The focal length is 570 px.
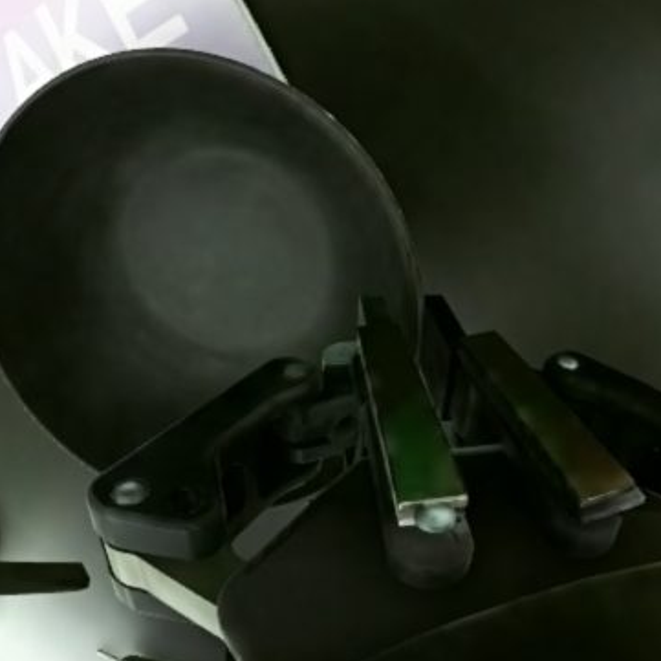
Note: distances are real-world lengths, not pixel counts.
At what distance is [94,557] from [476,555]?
373mm

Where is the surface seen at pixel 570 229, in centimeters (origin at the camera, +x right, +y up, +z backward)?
(9.9, 4.0, -21.6)

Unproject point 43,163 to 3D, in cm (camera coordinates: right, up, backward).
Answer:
(-11.0, 6.3, -19.1)

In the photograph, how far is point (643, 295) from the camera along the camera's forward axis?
0.222 m

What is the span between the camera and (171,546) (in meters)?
0.080

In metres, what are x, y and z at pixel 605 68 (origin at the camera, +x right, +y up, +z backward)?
(0.109, 0.099, -0.186)

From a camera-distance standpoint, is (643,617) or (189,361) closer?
(643,617)

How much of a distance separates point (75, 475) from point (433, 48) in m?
0.316

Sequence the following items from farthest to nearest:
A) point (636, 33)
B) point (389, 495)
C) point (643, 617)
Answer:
1. point (636, 33)
2. point (389, 495)
3. point (643, 617)

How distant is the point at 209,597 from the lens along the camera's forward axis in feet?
0.249

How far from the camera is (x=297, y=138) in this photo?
0.195 metres

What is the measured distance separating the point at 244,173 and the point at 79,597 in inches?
14.93

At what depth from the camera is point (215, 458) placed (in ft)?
0.310

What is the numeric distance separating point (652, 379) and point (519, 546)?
201 mm

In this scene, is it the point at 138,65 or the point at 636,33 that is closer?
the point at 138,65

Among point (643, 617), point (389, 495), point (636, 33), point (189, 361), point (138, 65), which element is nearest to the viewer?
point (643, 617)

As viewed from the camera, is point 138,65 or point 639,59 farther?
point 639,59

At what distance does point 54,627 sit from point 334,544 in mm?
505

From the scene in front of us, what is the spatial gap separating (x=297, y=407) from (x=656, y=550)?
0.241 ft

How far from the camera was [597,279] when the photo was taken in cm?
22.3

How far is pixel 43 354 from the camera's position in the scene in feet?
0.725

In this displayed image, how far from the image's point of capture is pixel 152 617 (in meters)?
0.387

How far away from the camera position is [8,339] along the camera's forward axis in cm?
20.7
